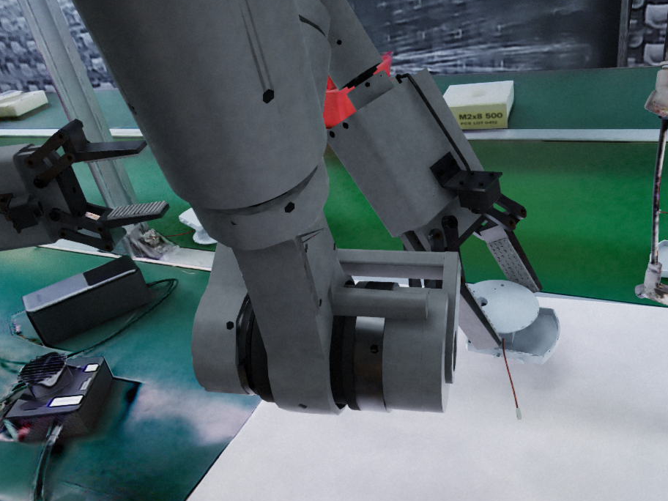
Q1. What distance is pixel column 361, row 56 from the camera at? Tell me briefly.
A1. Roughly 447 mm.

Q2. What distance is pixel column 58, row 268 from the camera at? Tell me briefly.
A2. Roughly 897 mm.

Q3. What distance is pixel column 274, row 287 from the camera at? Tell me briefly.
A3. Roughly 261 mm.

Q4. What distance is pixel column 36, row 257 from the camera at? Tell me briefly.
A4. Roughly 944 mm.

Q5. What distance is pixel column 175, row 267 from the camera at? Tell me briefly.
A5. Roughly 831 mm.

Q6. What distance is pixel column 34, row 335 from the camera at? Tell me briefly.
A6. Roughly 749 mm.

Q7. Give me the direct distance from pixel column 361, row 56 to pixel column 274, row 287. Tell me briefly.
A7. That's roughly 245 mm.

